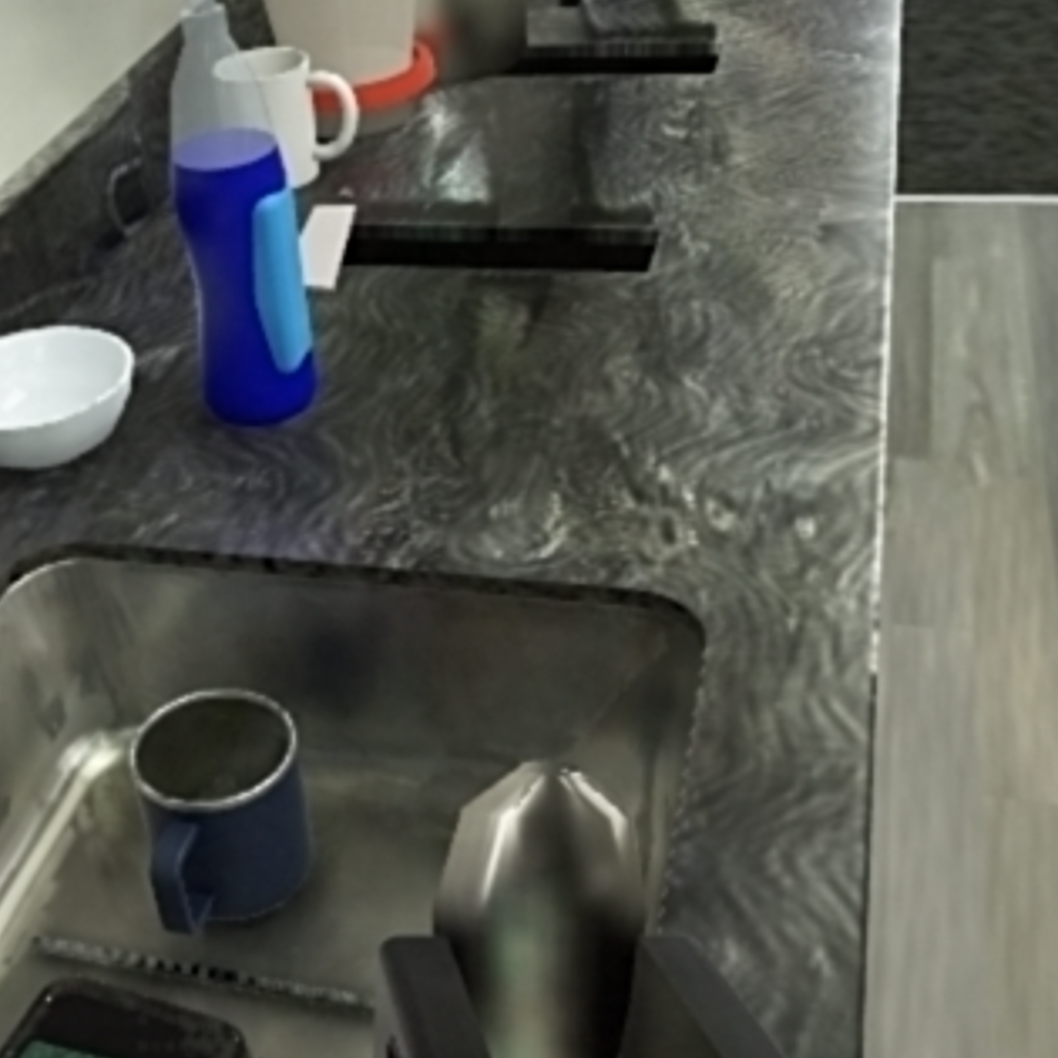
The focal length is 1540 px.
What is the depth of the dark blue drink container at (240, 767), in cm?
84.0
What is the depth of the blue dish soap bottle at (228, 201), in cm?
90.6
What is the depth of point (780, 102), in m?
1.32
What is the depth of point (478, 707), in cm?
87.9
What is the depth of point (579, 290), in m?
1.08
